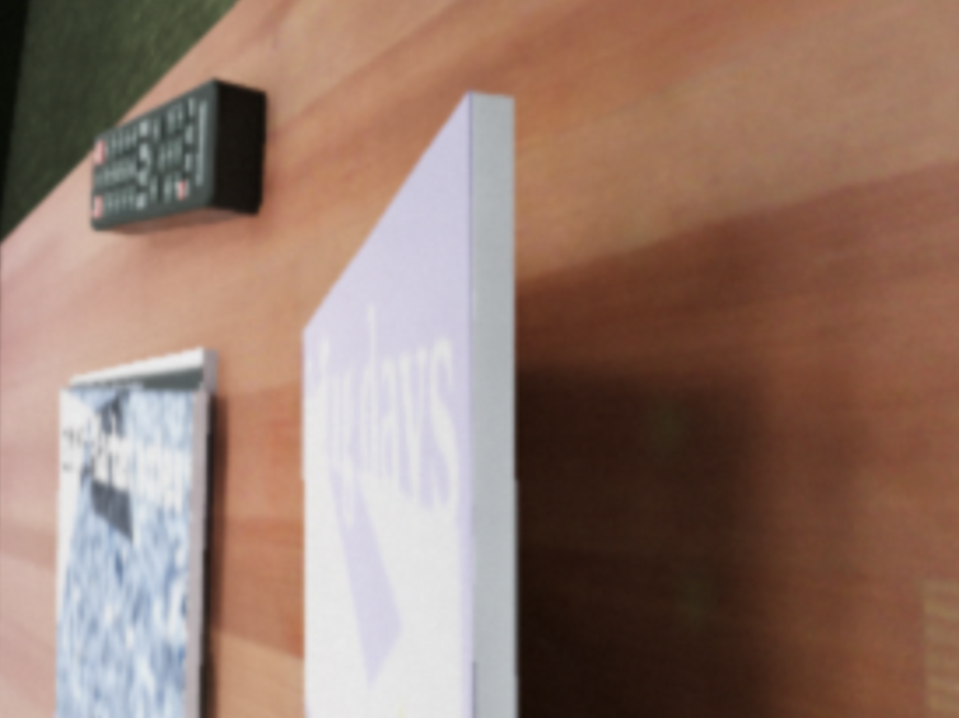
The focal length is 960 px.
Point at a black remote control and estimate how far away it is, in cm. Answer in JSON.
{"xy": [180, 187], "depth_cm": 33.6}
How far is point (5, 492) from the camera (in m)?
0.695
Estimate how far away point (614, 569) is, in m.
0.189
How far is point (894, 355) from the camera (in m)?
0.142
